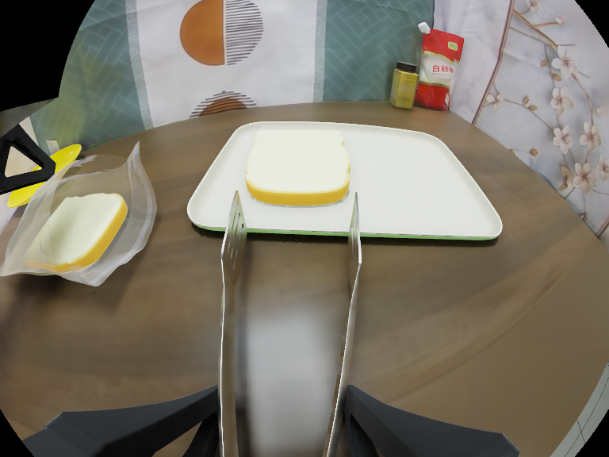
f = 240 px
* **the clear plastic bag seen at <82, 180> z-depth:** 9 inches
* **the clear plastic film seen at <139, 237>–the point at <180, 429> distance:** 7 inches
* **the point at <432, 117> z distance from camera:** 17 inches
